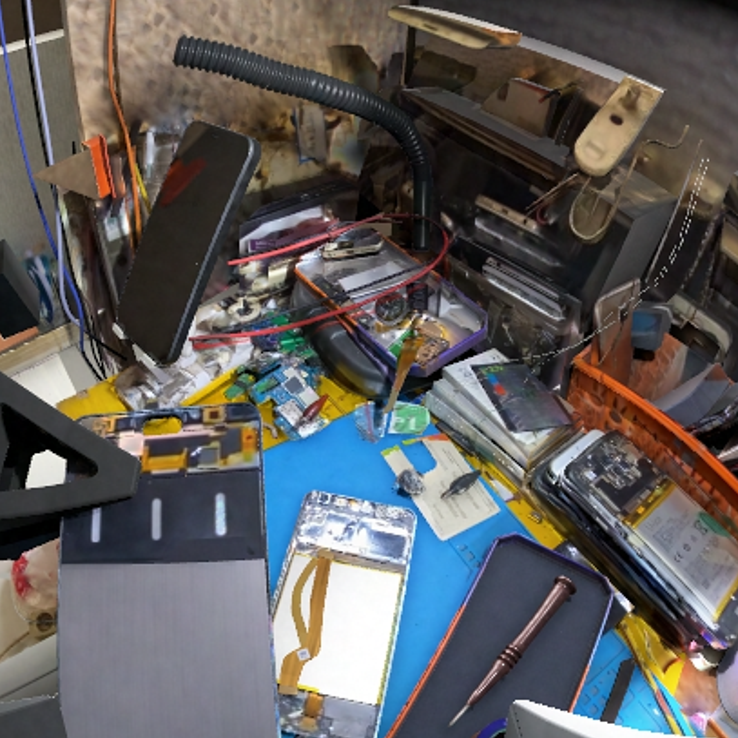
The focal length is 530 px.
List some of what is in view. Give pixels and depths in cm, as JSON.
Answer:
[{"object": "phone screen", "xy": [194, 653], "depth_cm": 14.5}, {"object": "ribbed hose", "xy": [316, 93], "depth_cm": 30.6}]

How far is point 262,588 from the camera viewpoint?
0.518 ft

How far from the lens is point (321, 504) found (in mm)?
348

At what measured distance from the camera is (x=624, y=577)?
1.005 ft

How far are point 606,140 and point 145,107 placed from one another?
1.114 ft

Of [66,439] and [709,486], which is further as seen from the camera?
[709,486]

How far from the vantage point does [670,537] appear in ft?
0.960

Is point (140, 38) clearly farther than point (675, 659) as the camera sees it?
Yes

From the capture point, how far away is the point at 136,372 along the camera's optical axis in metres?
0.421

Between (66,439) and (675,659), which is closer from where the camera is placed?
(66,439)

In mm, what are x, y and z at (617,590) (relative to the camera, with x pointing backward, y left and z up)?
(-311, -172, -146)

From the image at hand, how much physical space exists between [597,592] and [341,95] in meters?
0.367

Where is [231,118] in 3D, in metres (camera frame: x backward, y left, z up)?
(-0.438, 0.122, 0.231)

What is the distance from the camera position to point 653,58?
13.80 inches

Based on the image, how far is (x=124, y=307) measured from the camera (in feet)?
1.261

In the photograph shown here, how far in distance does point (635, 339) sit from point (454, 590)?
0.260 m

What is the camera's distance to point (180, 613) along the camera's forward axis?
0.151 m

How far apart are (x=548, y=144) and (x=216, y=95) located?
28.0 centimetres
